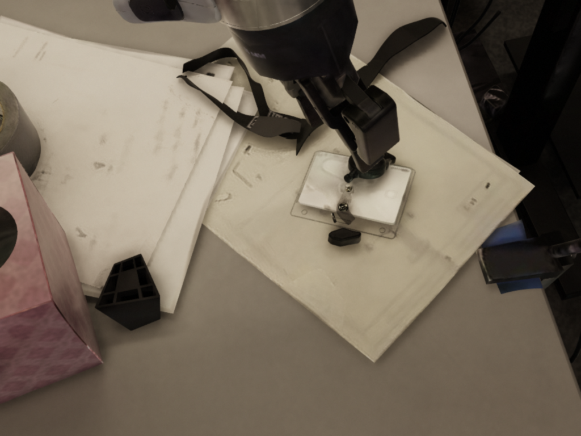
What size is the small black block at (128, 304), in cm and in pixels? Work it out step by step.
True size ≈ 5.1 cm
Edges: (112, 265), (138, 328)
Apparent size = √((138 - 112)² + (328 - 265)²) = 68 px
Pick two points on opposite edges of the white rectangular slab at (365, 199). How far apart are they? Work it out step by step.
True size ≈ 8.8 cm
Edges: (303, 179), (403, 212)
Apparent size = √((403 - 303)² + (212 - 179)²) = 105 px
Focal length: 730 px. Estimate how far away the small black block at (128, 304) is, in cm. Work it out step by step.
Distance from the camera = focal length · true size / apparent size = 730 · 5.1 / 68 = 54.7 cm
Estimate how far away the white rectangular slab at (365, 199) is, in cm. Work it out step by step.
Distance from the camera = focal length · true size / apparent size = 730 · 8.8 / 105 = 61.2 cm
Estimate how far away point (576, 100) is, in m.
1.430
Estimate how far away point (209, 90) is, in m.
0.650
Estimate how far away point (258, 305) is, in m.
0.565
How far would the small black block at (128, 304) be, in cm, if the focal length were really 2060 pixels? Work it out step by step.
Distance from the camera = focal length · true size / apparent size = 2060 · 5.1 / 68 = 154.5 cm
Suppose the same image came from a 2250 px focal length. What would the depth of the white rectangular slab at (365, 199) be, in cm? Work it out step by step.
Distance from the camera = focal length · true size / apparent size = 2250 · 8.8 / 105 = 188.6 cm
